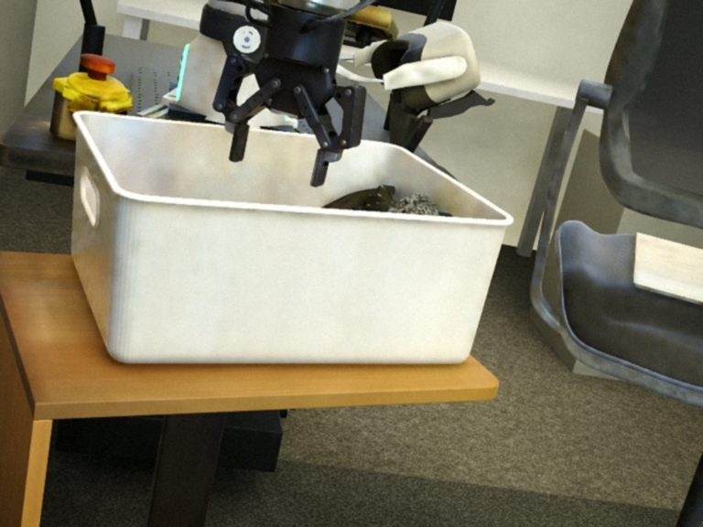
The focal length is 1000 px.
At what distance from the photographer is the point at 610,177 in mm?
992

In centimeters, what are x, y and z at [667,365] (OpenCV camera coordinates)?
(31.8, 10.3, 100.3)

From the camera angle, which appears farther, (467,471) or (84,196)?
(467,471)

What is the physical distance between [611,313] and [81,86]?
0.671m

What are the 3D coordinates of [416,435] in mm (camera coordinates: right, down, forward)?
(157, 413, 2384)

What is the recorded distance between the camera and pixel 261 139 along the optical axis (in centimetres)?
112.0

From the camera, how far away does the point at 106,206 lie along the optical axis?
85.2 cm

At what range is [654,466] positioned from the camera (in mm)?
2520

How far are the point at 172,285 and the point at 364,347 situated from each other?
0.200m

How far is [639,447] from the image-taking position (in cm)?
260.6

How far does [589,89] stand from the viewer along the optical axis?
1.019m

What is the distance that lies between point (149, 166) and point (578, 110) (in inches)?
18.06

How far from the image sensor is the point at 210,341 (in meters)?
0.875

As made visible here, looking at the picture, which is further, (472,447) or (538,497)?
(472,447)

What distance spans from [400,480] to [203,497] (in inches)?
32.76

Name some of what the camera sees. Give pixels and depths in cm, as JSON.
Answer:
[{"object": "white rectangular board", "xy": [675, 261], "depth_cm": 126.3}, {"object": "white basket", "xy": [254, 280], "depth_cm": 86.5}, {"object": "headset", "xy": [413, 68], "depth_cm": 130.1}]

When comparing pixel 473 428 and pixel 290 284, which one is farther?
pixel 473 428

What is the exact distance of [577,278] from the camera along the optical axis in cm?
111.8
